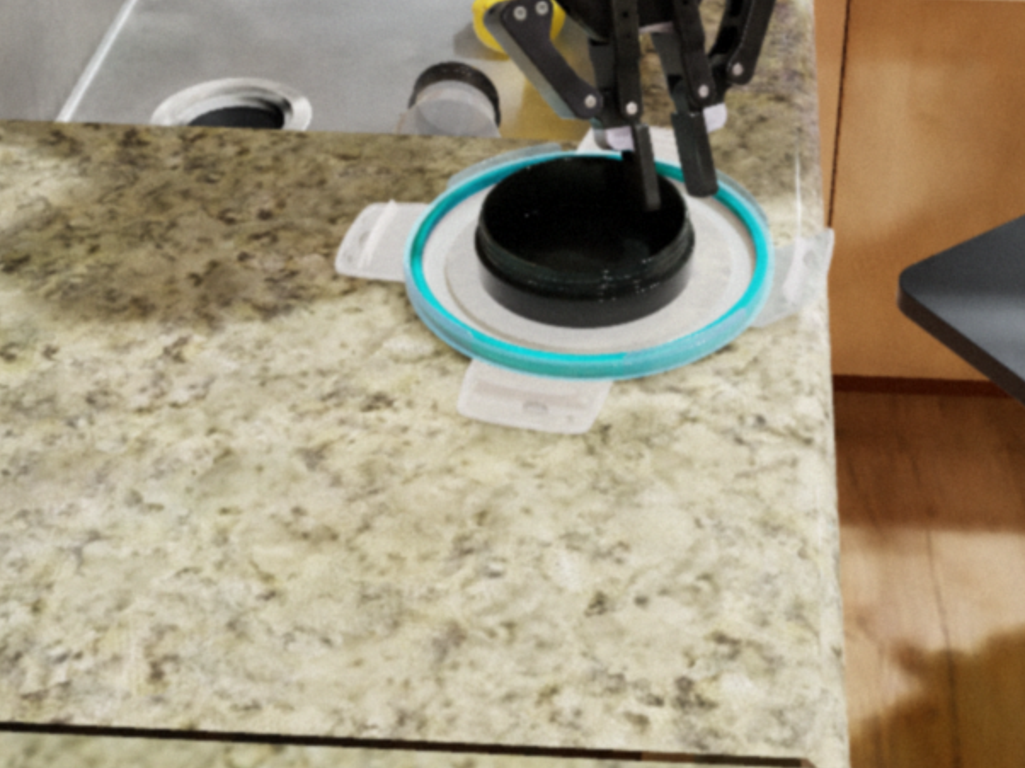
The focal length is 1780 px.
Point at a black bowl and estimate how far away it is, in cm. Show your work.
Location: (559, 240)
Endpoints: (473, 242), (694, 242)
Apparent size = 694 - 473 = 221 px
Physical size ≈ 9.5 cm
Distance = focal length * physical size / apparent size = 1780 * 9.5 / 221 = 76.5 cm
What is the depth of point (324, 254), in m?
0.79
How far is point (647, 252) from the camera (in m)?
0.79
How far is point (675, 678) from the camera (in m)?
0.60
